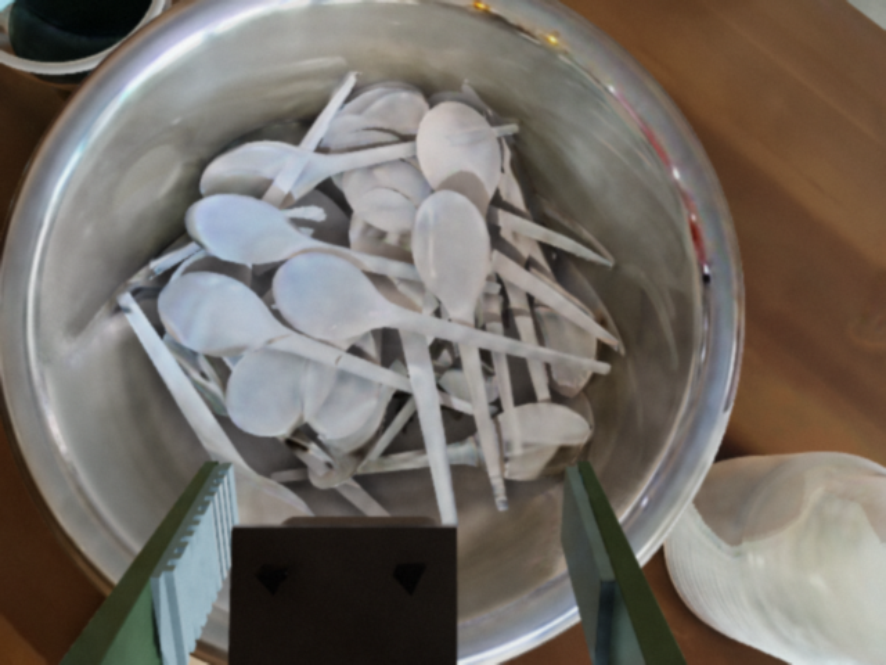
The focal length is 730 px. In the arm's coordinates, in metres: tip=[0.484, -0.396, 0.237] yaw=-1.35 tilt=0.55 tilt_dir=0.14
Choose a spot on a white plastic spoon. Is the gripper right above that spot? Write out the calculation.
White plastic spoon: at (229, 218)
Going straight down, the gripper lands at: (401, 497)
Error right in the picture ≈ -0.087 m
Error up in the picture ≈ 0.135 m
Picture right, in the arm's axes = (cos(yaw), sin(yaw)) = (cos(-1.35), sin(-1.35)) = (0.219, -0.976)
Picture up, in the arm's axes = (-sin(yaw), cos(yaw)) = (0.976, 0.219)
Move = error right · picture right + error up · picture up = -0.087 · (0.219, -0.976) + 0.135 · (0.976, 0.219) = (0.113, 0.114) m
New position = tip + move = (0.484, -0.396) + (0.113, 0.114) = (0.597, -0.282) m
Distance to move = √(0.113² + 0.114²) = 0.161 m
Lined up (within 0.02 m)? 0.161 ≥ 0.02, so no
